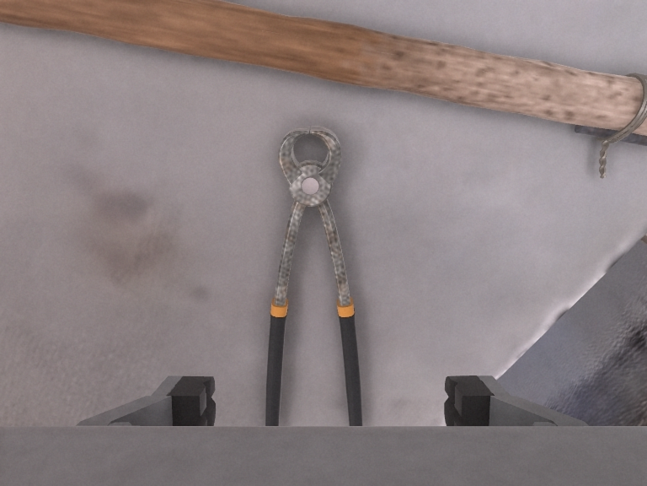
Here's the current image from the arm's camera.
The range from the camera to the spot at [270, 484] is 0.07 meters.
The real-world distance between the spot at [37, 473] and the spot at [334, 229] is approximately 0.17 meters.
From the look of it, the brown wooden pole at [133, 24] is 0.19 meters from the camera.
Measured from the camera, the closer of the spot at [339, 290] and the spot at [169, 451] is the spot at [169, 451].
